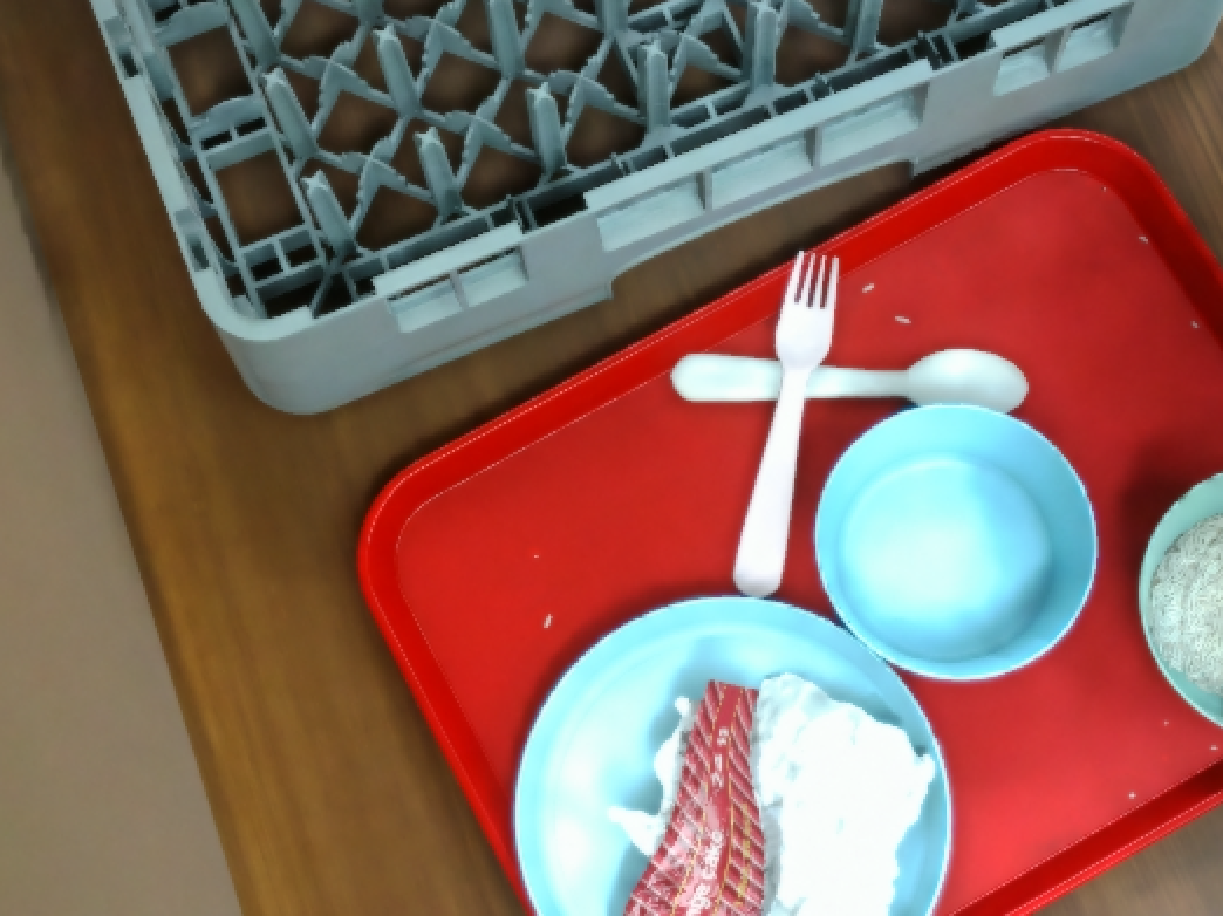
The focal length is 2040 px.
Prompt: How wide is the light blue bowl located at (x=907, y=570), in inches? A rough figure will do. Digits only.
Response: 5

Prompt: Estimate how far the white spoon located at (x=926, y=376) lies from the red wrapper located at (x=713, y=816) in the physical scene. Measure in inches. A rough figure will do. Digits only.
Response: 9

